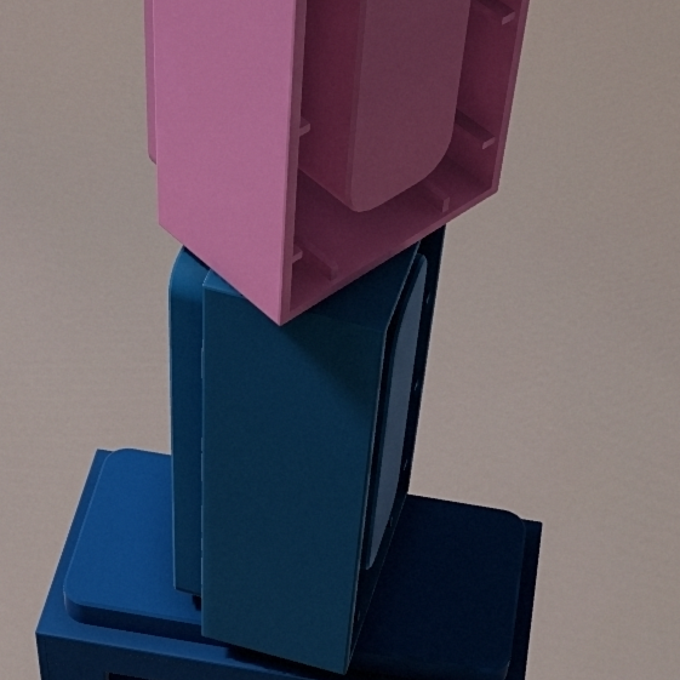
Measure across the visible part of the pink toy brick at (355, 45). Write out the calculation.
Physical span ~ 3.7 cm
Edges: (145, 45), (522, 45)
Apparent span = 522 - 145 = 377 px
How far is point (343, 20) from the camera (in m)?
0.159
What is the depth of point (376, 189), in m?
0.176
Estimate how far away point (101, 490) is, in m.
0.242
